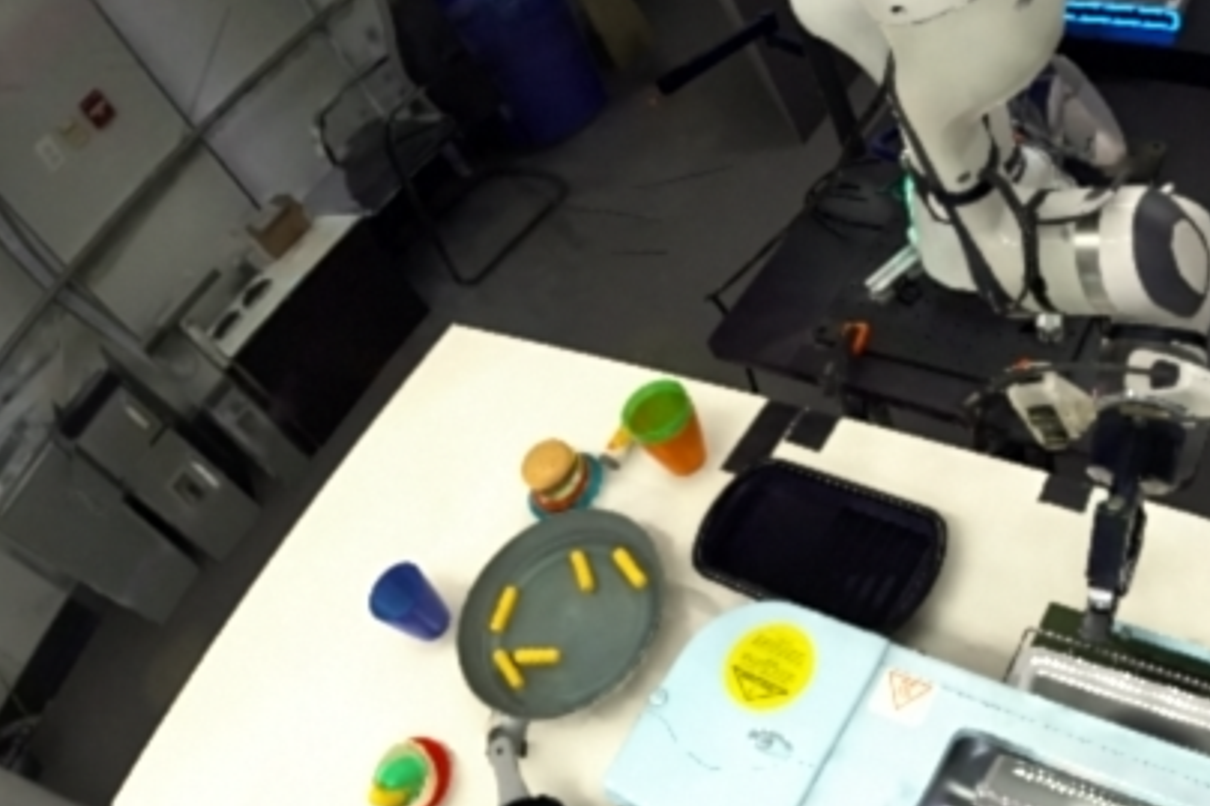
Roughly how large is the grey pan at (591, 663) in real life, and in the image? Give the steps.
Actual size ≈ 25.0 cm
Edges: (479, 698), (646, 530)
Size in pixels = √((646 - 479)² + (698 - 530)²) = 237 px
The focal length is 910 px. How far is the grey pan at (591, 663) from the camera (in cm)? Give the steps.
Distance = focal length × actual size / size in pixels = 910 × 25.0 / 237 = 96.0 cm
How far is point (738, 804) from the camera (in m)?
0.561
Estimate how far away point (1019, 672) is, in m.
0.653
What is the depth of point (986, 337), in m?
0.955
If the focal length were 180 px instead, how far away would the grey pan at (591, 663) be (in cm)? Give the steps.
Distance = focal length × actual size / size in pixels = 180 × 25.0 / 237 = 19.0 cm
